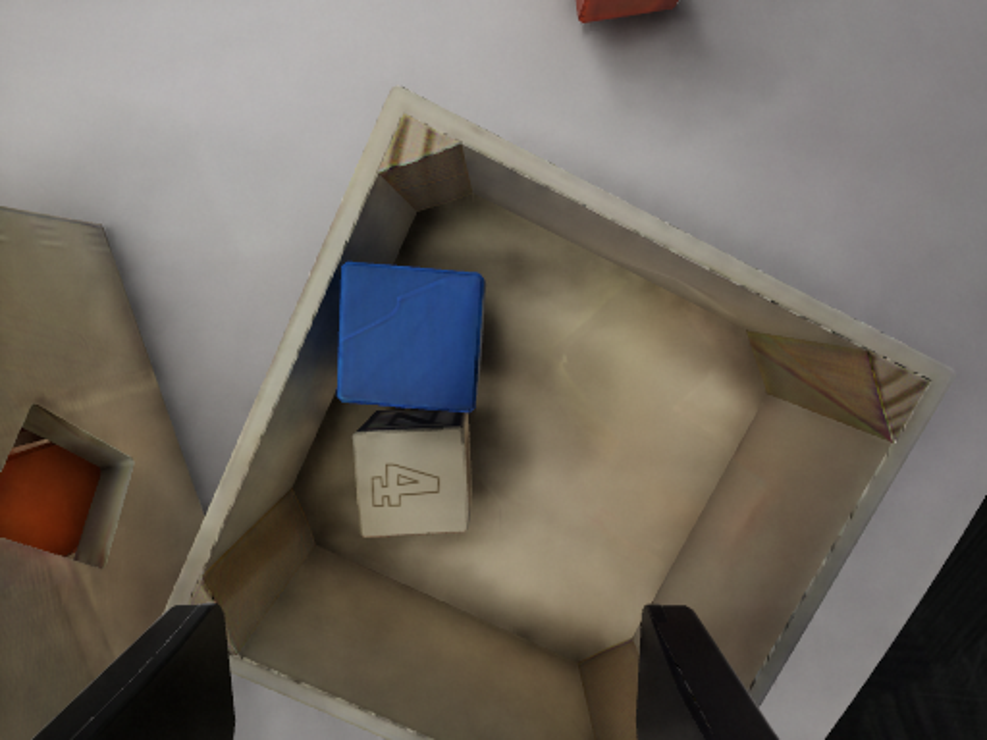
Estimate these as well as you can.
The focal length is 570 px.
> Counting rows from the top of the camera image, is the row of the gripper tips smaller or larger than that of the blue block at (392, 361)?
larger
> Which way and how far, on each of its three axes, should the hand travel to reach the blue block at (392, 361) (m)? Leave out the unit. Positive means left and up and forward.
(0.013, 0.037, 0.040)
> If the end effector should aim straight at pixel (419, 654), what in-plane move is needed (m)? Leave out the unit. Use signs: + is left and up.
(0.012, -0.047)
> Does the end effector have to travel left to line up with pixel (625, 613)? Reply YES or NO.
NO
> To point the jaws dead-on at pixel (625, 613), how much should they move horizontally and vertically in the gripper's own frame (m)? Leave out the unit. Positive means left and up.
(-0.052, -0.053)
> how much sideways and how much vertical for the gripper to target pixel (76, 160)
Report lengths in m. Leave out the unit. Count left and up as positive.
(0.118, 0.091)
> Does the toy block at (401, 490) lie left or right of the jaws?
left
